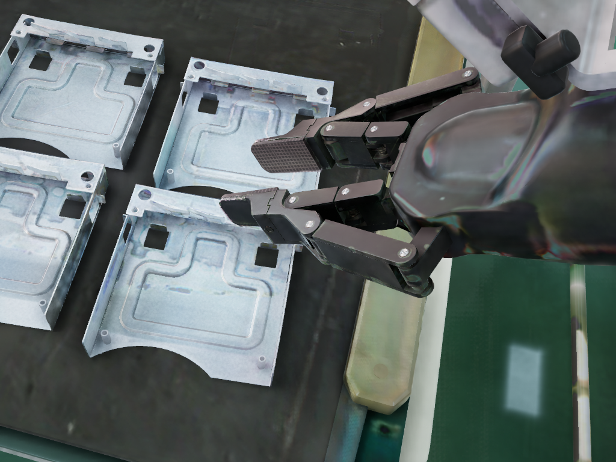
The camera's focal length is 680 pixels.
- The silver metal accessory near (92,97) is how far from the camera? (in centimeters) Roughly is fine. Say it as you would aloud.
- fifty-one centimetres
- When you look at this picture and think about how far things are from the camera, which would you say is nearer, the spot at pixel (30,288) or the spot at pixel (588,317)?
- the spot at pixel (30,288)
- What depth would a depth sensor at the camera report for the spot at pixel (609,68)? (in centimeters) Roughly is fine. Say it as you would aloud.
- twenty centimetres
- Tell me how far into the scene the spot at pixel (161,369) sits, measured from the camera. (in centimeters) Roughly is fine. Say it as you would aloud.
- forty centimetres
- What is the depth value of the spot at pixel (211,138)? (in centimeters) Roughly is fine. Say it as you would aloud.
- fifty centimetres
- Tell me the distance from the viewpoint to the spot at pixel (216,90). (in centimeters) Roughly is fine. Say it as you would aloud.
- fifty-three centimetres
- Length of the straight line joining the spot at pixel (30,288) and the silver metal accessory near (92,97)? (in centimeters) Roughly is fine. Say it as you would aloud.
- sixteen centimetres
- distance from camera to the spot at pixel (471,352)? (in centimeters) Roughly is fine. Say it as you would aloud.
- one hundred thirty-two centimetres
